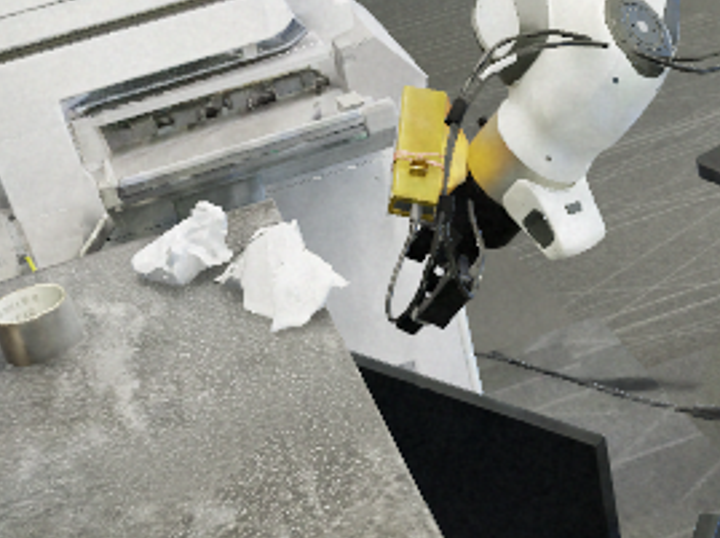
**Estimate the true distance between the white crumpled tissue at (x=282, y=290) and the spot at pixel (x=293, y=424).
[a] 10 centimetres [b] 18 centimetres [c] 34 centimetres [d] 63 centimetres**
b

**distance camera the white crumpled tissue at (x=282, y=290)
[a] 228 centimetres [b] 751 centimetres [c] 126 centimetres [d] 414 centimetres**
c

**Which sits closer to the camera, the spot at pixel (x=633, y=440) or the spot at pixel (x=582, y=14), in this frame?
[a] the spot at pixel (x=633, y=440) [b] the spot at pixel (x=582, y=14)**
b

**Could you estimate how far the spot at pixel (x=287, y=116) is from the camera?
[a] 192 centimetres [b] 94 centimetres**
a

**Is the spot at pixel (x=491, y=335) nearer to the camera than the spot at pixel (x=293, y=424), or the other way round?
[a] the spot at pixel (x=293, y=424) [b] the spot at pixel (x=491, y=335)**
a

